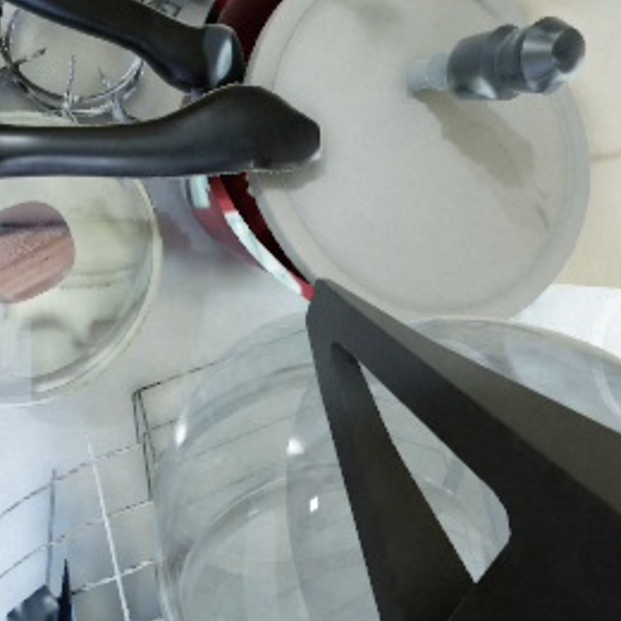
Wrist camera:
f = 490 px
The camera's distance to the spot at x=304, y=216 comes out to 29.6 centimeters.
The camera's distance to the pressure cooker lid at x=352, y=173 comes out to 29.6 centimeters.
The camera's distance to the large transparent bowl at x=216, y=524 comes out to 27.8 centimeters.
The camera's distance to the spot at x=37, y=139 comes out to 19.9 centimeters.
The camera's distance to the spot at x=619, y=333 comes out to 37.2 centimeters.
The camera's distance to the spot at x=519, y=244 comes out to 36.5 centimeters.
